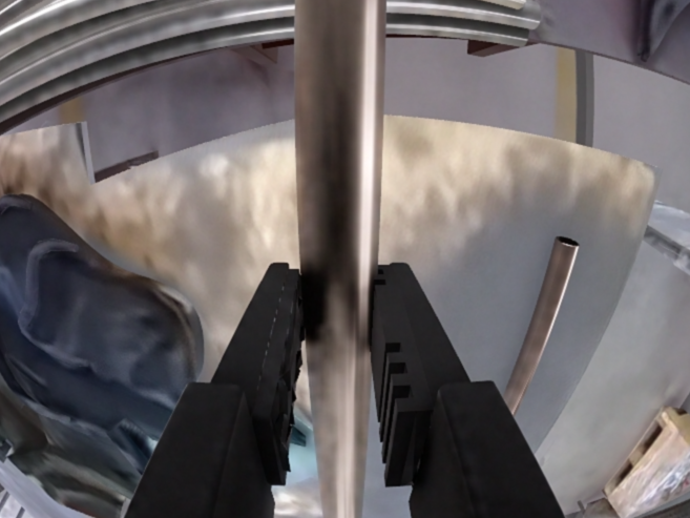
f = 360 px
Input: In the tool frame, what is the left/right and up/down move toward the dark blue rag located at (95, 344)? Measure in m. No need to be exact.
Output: You'd move 0.14 metres to the left and 0.07 metres down.
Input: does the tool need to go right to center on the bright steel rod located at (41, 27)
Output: no
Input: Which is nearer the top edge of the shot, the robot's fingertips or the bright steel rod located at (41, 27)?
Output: The bright steel rod located at (41, 27) is nearer the top of the shot than the robot's fingertips.
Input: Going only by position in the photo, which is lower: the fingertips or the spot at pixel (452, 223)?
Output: The fingertips are lower in the photo.
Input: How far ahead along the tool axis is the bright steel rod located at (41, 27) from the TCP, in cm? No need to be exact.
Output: 7 centimetres more.
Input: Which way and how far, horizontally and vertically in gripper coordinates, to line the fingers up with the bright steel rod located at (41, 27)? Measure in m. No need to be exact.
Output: The alignment correction needed for the bright steel rod located at (41, 27) in the tool frame is 0.13 metres to the left and 0.09 metres up.
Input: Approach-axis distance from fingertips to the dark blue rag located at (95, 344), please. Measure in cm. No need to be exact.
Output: Close to 7 centimetres.
